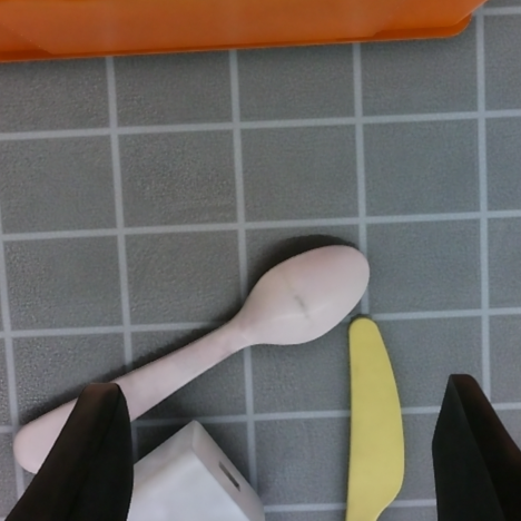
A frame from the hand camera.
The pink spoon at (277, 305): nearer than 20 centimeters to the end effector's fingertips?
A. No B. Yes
B.
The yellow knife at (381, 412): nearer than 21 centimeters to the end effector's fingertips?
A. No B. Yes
B.
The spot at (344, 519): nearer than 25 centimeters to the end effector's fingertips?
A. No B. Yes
B.
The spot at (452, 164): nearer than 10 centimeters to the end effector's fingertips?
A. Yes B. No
B.
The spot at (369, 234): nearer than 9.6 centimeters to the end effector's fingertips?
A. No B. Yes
A.
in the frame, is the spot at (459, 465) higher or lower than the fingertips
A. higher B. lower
B.
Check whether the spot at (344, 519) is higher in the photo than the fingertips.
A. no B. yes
A.
